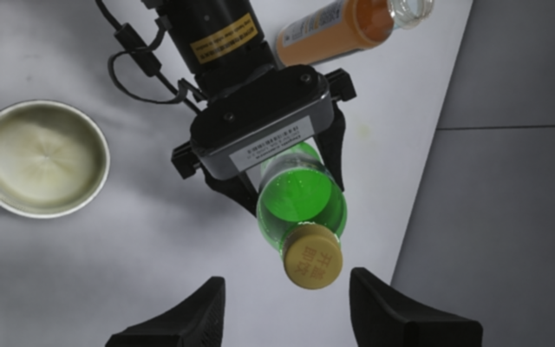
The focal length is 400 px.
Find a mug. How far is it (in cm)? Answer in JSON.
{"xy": [51, 176], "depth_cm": 35.0}
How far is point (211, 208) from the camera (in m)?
0.436
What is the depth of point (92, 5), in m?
0.368
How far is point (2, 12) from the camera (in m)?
0.335
